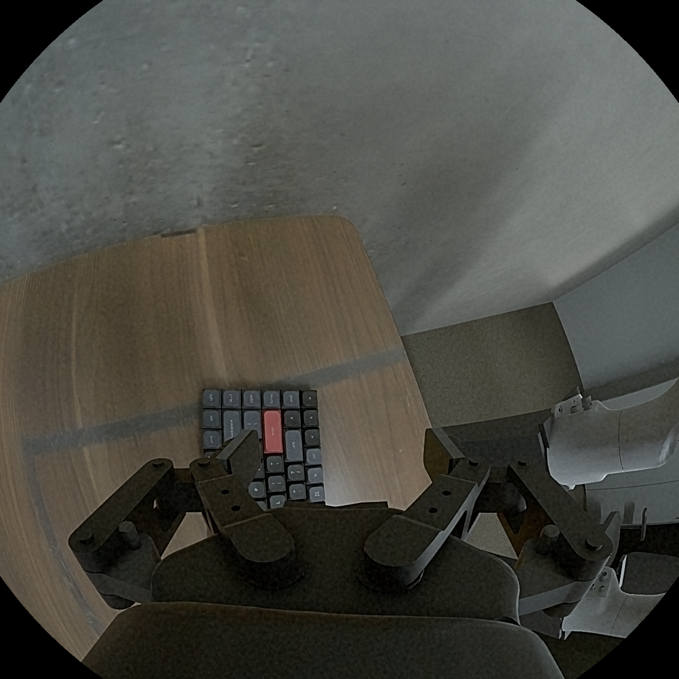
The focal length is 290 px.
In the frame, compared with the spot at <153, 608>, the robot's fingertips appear higher.
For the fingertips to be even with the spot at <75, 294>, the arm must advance 8.9 centimeters.
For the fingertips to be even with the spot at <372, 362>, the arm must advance 19.5 centimeters.
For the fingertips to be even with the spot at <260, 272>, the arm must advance 18.8 centimeters.
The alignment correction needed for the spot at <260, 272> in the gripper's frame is 10.0 centimeters left and 12.2 centimeters up.
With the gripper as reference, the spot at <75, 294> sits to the left.
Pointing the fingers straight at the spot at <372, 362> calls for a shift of 3.2 centimeters right and 1.5 centimeters up.
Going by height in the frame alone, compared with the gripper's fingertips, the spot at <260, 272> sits higher.
